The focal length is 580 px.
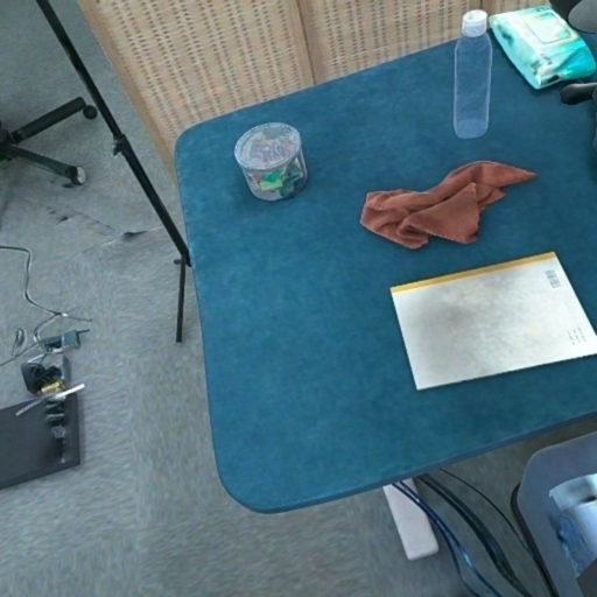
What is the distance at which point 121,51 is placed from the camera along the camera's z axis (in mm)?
1356

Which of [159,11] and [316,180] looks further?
[159,11]

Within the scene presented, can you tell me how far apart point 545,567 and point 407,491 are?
0.33 meters

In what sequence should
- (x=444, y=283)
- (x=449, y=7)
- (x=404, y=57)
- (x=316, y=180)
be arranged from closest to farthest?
1. (x=444, y=283)
2. (x=316, y=180)
3. (x=404, y=57)
4. (x=449, y=7)

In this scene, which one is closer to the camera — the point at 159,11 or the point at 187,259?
the point at 159,11

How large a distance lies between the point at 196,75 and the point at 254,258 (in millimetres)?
814

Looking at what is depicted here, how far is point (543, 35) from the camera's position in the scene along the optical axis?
36.11 inches

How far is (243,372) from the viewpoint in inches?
29.01

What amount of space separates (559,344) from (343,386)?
25.3cm

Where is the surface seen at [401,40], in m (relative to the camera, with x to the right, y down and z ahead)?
(0.274, -0.687, 1.537)

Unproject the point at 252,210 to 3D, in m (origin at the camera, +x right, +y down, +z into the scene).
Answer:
(-0.072, -0.137, 0.901)

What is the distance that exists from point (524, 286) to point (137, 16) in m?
1.07

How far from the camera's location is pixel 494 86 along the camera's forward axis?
946 millimetres

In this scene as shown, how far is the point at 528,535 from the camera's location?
3.482 ft

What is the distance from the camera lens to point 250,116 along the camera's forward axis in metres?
1.04

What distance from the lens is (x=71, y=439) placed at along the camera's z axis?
1.54 meters

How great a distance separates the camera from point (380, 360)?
705 millimetres

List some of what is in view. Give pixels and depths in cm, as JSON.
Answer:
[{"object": "clear plastic jar", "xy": [259, 185], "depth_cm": 87.9}, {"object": "clear bottle", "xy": [471, 126], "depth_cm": 86.9}, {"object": "reddish brown cloth", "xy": [451, 208], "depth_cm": 79.3}]
